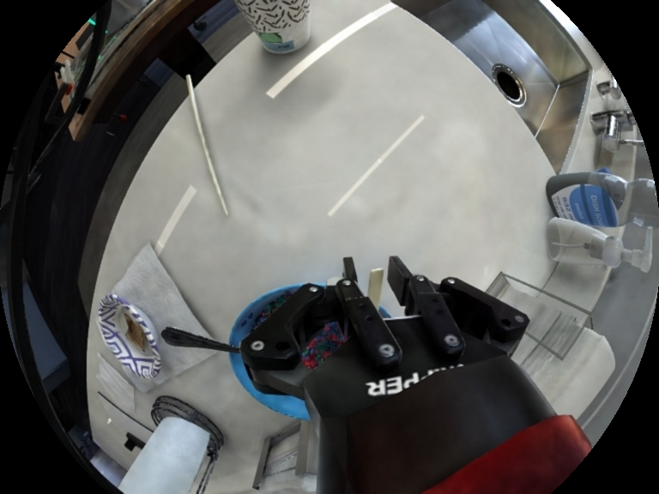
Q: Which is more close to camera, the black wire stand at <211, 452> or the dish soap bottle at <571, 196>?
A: The nearer to the camera, of the black wire stand at <211, 452> and the dish soap bottle at <571, 196>, is the dish soap bottle.
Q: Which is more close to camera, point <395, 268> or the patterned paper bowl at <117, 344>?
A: The nearer to the camera, of point <395, 268> and the patterned paper bowl at <117, 344>, is point <395, 268>.
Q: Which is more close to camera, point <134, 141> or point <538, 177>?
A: The nearer to the camera, of point <134, 141> and point <538, 177>, is point <538, 177>.
